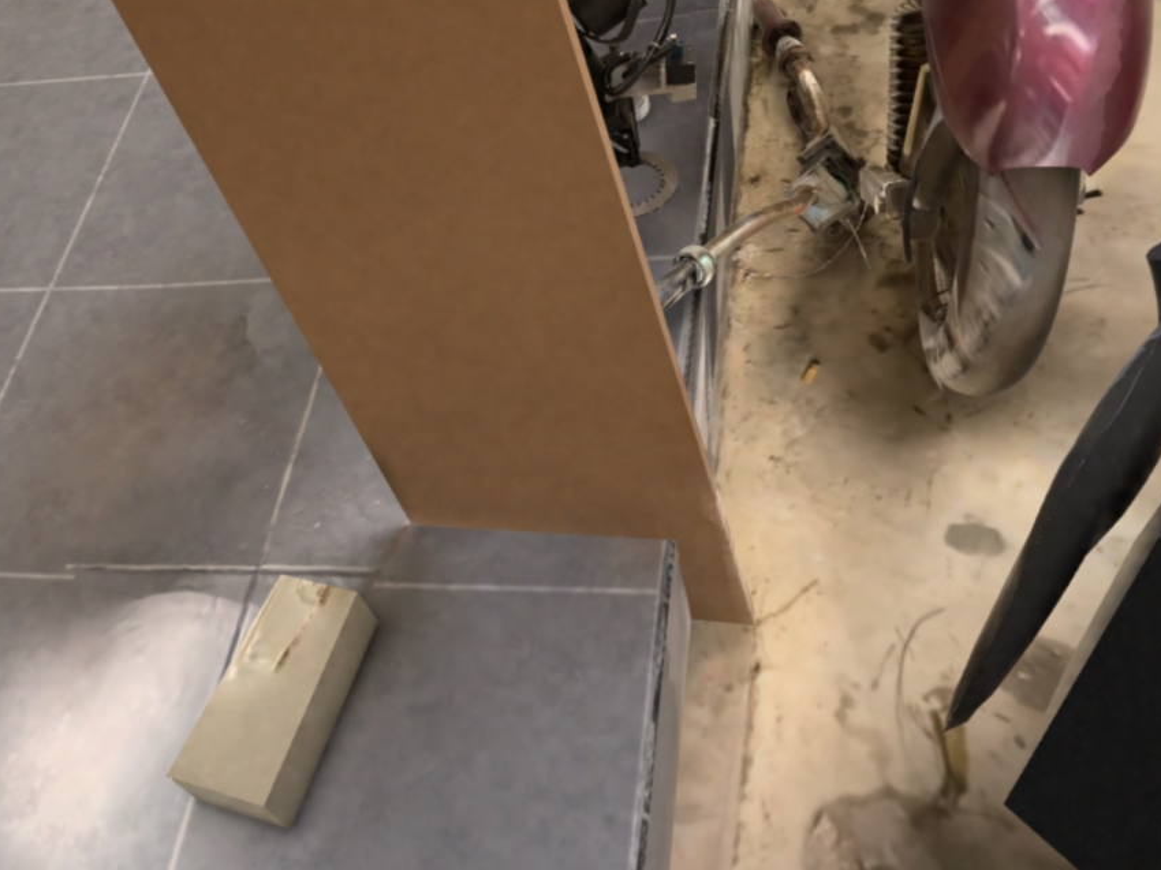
Question: Would a 20 centimetres slot accommodate the block widthwise?
Answer: Yes

Question: How much length does the block have? [cm] No need to be exact. Say it as you would aloud.
Answer: Twenty-two centimetres

